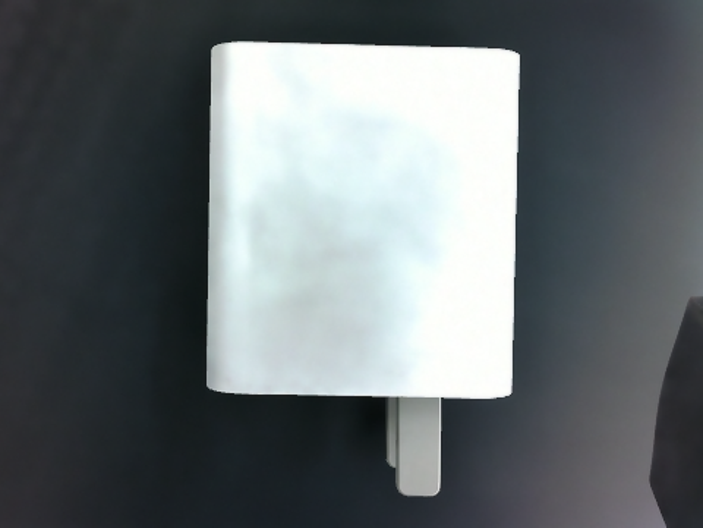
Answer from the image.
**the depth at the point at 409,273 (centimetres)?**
roughly 14.3 cm

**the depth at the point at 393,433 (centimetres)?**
roughly 16.4 cm

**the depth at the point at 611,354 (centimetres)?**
roughly 17.5 cm

